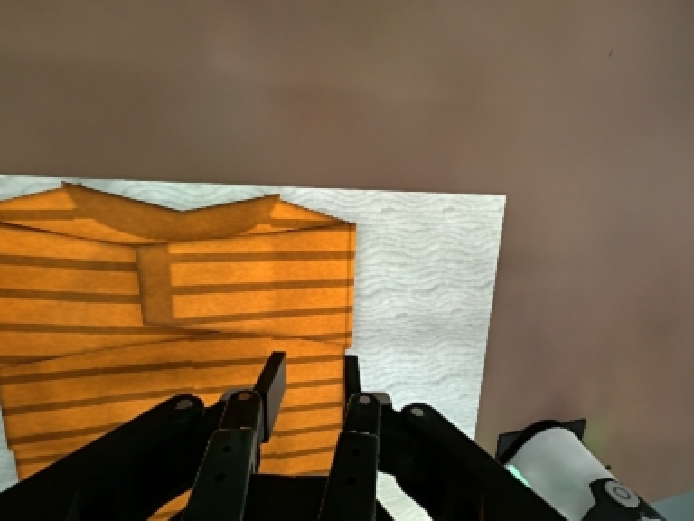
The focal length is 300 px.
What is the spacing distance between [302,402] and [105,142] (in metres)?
0.31

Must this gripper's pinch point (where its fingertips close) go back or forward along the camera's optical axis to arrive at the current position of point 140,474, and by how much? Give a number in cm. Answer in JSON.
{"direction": "back", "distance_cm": 6.1}

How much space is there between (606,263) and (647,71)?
268 mm

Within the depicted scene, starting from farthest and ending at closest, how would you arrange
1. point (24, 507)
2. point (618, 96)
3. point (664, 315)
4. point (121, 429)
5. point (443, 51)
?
point (664, 315)
point (618, 96)
point (443, 51)
point (121, 429)
point (24, 507)

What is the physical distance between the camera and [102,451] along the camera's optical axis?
0.08 meters

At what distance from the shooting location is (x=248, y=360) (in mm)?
279

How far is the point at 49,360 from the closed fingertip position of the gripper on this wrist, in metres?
0.24

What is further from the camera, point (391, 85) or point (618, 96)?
point (618, 96)

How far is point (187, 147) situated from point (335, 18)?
0.20 metres

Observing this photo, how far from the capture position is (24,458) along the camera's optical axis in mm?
252

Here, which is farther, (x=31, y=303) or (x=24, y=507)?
(x=31, y=303)

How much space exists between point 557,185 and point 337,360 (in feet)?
1.25

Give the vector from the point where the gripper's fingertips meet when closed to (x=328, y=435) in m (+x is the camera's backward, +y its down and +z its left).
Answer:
(-0.159, 0.124, 0.004)

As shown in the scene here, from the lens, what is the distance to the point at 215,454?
7.8cm

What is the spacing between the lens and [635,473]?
0.59 metres

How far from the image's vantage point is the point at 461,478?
0.274 feet

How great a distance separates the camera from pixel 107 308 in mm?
239

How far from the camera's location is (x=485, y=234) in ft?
1.03

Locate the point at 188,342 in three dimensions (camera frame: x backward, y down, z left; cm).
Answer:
(-26.3, 7.1, 13.6)

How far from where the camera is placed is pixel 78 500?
7.1 centimetres

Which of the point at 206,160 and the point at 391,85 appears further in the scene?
the point at 391,85

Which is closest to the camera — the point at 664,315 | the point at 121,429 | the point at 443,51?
the point at 121,429

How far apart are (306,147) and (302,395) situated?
25.8 cm

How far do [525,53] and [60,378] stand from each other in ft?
1.89

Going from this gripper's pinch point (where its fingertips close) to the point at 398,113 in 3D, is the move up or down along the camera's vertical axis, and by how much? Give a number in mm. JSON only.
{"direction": "up", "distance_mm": 225}

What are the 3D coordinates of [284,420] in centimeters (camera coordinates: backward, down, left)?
(-29.9, 15.7, 6.1)

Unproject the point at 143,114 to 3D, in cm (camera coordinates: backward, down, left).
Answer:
(-29.3, -13.9, 19.5)
